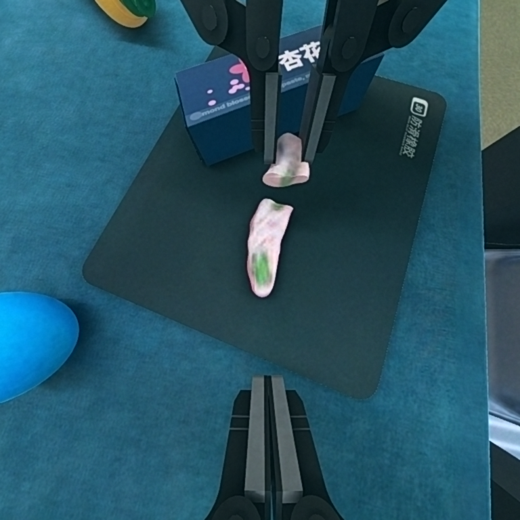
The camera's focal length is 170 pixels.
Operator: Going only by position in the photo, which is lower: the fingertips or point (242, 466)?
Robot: point (242, 466)
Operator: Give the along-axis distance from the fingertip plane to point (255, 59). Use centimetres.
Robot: 1.7cm
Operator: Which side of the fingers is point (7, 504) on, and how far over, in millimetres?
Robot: 171mm left
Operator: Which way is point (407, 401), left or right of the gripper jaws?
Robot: right
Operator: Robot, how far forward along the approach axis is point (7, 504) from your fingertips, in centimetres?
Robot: 2.2cm
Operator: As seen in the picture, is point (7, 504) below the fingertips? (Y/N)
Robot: Y
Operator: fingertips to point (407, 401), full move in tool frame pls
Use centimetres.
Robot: 10.3cm right; 4.7cm down; 4.3cm forward
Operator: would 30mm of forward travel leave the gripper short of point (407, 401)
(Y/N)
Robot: Y
